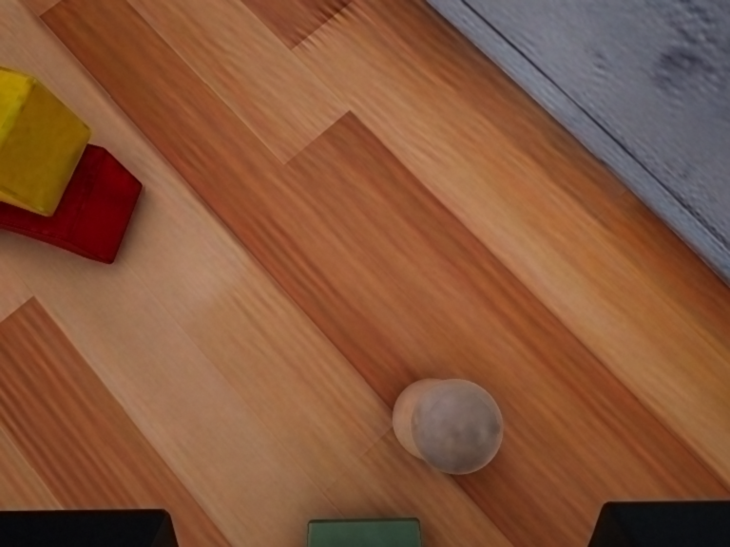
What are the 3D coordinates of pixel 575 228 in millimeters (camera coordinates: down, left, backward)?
(-15, -70, -189)

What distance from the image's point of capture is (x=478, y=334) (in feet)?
0.595

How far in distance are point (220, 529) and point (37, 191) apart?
109mm

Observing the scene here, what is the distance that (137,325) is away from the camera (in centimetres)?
18.3

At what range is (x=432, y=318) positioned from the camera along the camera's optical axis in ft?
0.599

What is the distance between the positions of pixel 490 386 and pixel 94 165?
0.442 feet

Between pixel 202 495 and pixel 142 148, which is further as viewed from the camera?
pixel 142 148

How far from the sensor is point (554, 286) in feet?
0.605

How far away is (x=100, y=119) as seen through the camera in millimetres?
199

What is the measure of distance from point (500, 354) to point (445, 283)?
0.028 m

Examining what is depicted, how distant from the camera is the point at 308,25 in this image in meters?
0.206

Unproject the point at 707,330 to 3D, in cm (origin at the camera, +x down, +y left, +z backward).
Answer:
(1.8, -10.9, -18.1)

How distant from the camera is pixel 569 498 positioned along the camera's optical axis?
0.170m

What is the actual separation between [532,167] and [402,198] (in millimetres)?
46

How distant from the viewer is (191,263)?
0.187 m

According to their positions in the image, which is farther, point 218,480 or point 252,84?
point 252,84
